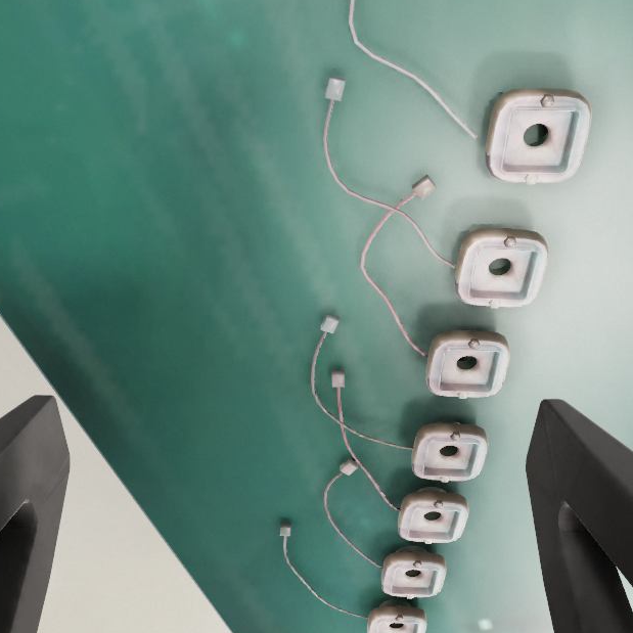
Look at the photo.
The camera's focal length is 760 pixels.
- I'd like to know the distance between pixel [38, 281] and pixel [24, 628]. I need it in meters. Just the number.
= 0.154
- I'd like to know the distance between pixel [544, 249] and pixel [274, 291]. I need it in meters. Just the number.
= 0.081
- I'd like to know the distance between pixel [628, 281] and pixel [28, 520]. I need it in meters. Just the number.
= 0.193
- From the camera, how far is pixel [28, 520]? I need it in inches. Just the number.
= 3.9
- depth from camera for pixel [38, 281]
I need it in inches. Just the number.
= 9.2
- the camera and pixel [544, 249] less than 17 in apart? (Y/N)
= Y
